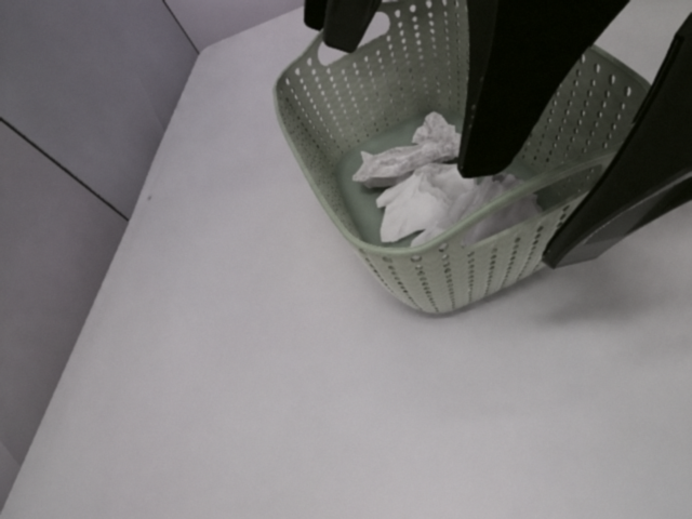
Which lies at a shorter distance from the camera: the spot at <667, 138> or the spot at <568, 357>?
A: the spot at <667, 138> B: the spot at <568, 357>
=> A: the spot at <667, 138>
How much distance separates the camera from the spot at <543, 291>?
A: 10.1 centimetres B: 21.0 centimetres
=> B: 21.0 centimetres
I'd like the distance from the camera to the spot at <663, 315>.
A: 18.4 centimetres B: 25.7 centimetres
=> A: 18.4 centimetres
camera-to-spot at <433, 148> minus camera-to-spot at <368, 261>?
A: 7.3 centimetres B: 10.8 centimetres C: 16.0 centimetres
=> B: 10.8 centimetres
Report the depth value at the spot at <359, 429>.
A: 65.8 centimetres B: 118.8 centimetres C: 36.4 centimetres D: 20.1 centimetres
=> D: 20.1 centimetres
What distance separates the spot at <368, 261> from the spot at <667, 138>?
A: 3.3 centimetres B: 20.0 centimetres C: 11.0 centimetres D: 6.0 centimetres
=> C: 11.0 centimetres
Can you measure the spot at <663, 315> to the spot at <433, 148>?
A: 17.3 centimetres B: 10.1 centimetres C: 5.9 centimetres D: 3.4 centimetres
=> A: 17.3 centimetres
